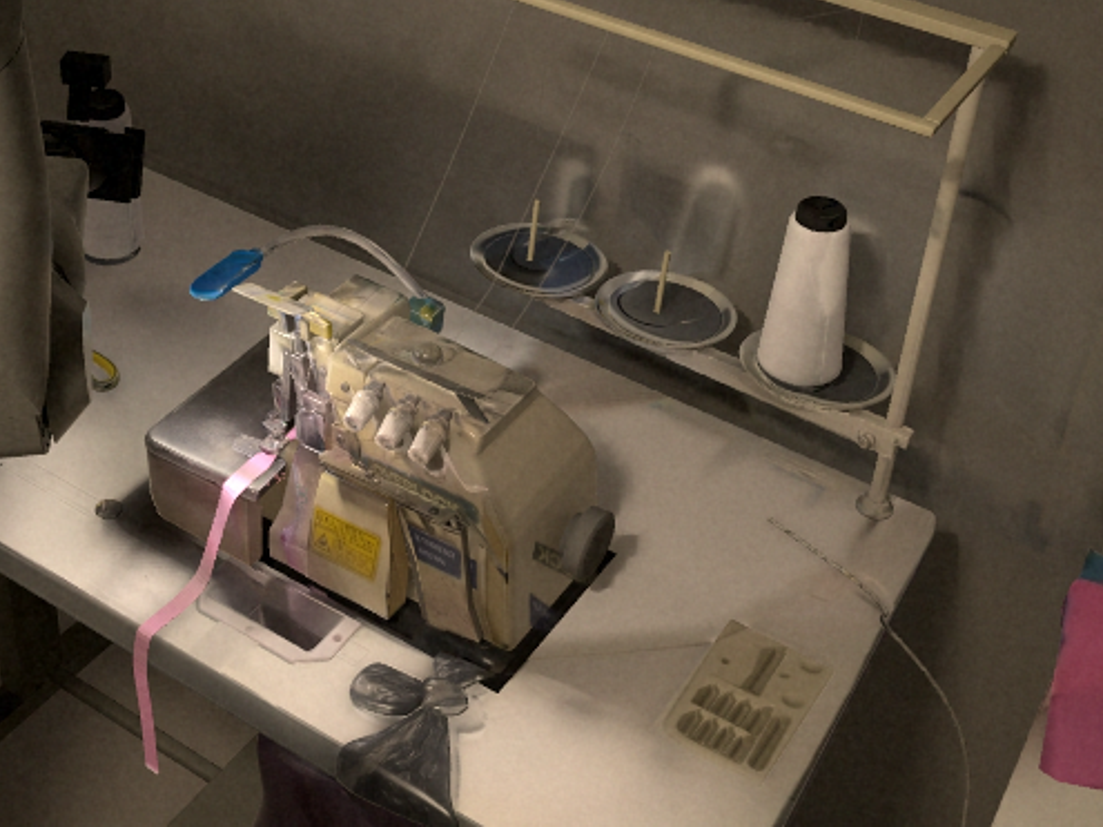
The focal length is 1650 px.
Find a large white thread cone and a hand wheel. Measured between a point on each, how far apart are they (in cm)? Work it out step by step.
Large white thread cone: pixel (796, 304), depth: about 143.8 cm
Hand wheel: pixel (584, 542), depth: about 134.3 cm
Gap across the image: about 28.0 cm
Depth gap = 143.8 - 134.3 = 9.5 cm
Straight-line distance = sqrt(gap across the image^2 + depth gap^2) = sqrt(28.0^2 + 9.5^2) = 29.6 cm
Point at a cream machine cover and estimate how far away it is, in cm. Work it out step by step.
Pixel: (308, 531)
Edges: (283, 498), (472, 595)
Size in the image = sqrt((472 - 283)^2 + (595 - 498)^2) = 212 px
True size: about 18.6 cm
Depth = focal length * true size / size in the image = 1650 * 18.6 / 212 = 144.8 cm
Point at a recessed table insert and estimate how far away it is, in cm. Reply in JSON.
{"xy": [299, 643], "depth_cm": 143.4}
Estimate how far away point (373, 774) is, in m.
1.269
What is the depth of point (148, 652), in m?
1.373
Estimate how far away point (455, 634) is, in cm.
137.6
